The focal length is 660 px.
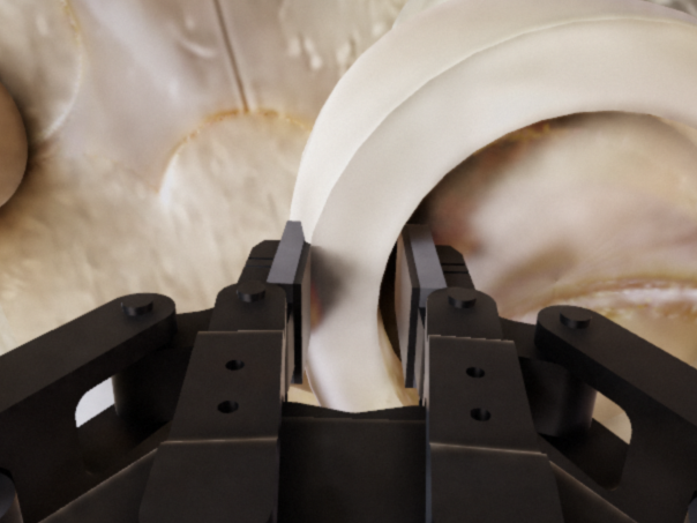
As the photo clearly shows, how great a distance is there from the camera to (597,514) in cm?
7.2

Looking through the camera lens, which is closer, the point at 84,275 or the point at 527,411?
the point at 527,411

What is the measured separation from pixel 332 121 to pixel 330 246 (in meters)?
0.036

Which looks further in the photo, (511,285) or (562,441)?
(511,285)

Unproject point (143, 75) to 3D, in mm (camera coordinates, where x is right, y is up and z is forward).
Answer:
(-137, 125, 447)

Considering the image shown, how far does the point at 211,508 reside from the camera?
0.197 feet

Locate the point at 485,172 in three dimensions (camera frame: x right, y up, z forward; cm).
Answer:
(3.2, 2.1, 15.5)

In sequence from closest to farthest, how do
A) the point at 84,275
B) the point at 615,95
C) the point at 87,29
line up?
the point at 615,95, the point at 87,29, the point at 84,275

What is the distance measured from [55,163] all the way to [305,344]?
1.316ft

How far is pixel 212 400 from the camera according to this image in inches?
3.12

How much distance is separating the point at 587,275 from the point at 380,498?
0.108 metres

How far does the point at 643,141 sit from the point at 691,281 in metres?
0.039

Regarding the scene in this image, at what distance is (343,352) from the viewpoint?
0.493 feet

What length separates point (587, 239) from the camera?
160mm

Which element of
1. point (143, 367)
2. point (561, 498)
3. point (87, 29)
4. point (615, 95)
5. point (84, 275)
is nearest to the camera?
point (561, 498)

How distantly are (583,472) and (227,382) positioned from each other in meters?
0.060

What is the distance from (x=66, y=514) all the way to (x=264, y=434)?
0.022 m

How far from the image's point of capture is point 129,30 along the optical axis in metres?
0.436

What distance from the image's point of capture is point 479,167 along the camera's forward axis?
15.4cm

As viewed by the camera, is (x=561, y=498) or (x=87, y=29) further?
(x=87, y=29)

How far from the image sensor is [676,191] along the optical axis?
0.156 meters

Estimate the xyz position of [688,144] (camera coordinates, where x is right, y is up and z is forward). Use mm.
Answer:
(78, 27, 152)

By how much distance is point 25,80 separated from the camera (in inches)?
17.75
